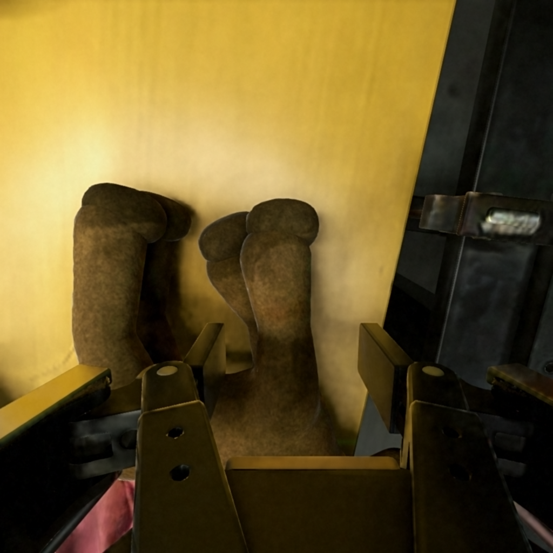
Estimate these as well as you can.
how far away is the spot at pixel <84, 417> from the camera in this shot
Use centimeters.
7.0cm
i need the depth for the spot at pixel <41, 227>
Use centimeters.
16.6cm
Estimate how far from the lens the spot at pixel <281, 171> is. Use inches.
6.1in
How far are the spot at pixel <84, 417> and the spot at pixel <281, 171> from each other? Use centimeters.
12.9cm
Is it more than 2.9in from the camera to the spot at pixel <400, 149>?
Yes
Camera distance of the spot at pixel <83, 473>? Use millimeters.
71mm
